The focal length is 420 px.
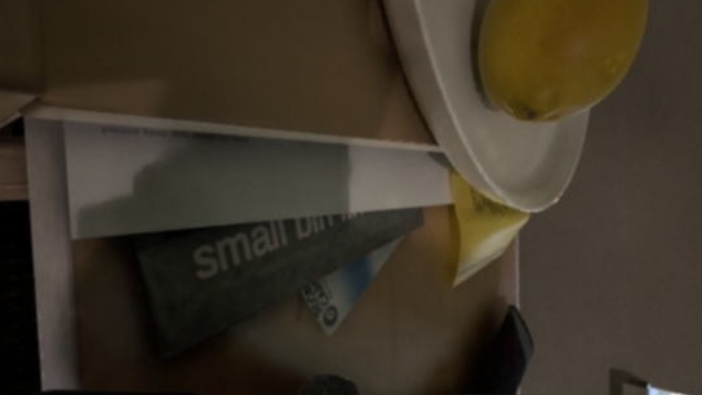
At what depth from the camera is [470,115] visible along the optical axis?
19.8cm

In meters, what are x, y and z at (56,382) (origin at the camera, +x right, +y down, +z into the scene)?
(-0.079, 0.049, 0.108)

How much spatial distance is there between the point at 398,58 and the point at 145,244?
0.373ft

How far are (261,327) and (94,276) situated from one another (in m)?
0.064

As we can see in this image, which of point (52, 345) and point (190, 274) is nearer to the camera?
point (52, 345)

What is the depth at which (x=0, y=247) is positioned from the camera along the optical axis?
62.1 cm

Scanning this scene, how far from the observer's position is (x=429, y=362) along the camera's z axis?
10.01 inches

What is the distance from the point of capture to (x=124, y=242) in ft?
0.398

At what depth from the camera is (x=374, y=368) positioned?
0.213 meters

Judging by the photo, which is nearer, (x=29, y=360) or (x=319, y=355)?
(x=319, y=355)

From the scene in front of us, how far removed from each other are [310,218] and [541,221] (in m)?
0.378

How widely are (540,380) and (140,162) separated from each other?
505 mm

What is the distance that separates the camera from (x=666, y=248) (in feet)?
1.324

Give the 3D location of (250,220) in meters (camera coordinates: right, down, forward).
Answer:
(-0.035, 0.008, 0.145)

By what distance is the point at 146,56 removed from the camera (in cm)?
9.1

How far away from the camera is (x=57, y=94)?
78 mm

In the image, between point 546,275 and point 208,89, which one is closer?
point 208,89
